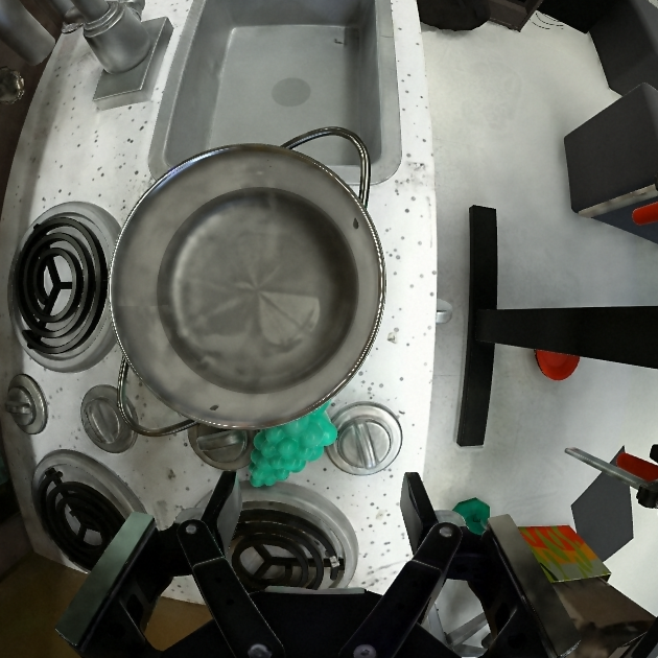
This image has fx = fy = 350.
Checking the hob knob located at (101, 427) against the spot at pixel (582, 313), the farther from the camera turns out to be the spot at pixel (582, 313).
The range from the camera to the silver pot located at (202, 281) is 7.9 inches.
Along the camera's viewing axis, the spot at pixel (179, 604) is 8.8 inches out.
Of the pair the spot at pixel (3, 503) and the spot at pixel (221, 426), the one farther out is the spot at pixel (3, 503).
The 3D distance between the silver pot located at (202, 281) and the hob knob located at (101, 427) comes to 5.1 inches.
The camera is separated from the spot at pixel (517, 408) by 32.3 inches.
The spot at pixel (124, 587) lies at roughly 2.9 inches from the camera.
